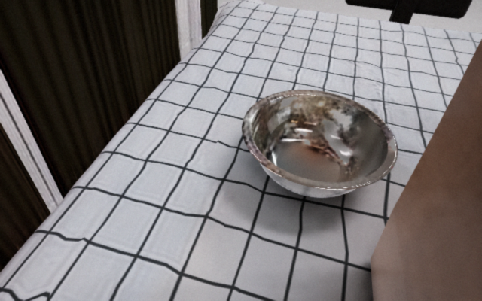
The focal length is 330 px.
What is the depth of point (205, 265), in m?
0.245
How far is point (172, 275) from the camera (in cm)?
23.8
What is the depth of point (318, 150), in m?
0.338
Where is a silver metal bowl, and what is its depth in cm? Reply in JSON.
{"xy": [348, 136], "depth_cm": 33.4}
